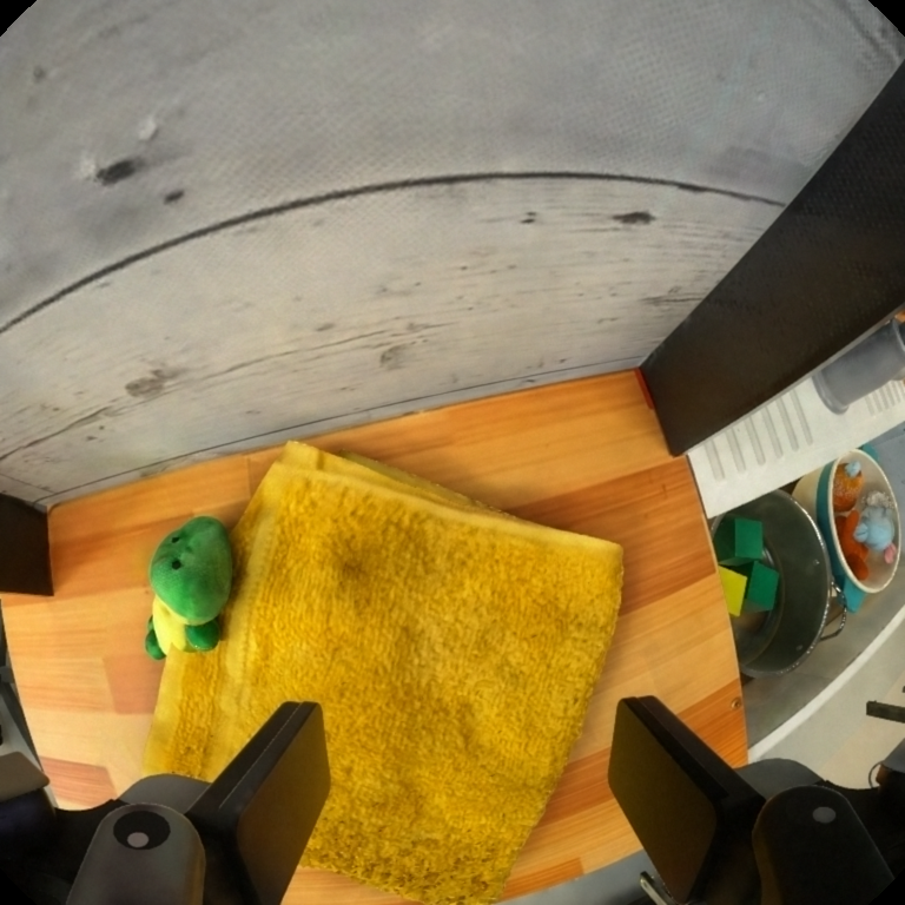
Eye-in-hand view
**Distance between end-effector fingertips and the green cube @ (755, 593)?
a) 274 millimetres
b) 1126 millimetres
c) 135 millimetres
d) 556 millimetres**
a

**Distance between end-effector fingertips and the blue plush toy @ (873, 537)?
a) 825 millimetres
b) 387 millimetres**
b

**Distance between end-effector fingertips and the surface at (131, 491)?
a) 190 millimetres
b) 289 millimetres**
a

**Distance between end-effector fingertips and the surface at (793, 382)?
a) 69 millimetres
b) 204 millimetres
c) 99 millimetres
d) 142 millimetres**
d

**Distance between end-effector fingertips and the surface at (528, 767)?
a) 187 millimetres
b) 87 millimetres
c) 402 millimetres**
b

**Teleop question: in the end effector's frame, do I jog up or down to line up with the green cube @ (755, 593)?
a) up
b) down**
b

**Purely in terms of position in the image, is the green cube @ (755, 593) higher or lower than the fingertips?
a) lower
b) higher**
b

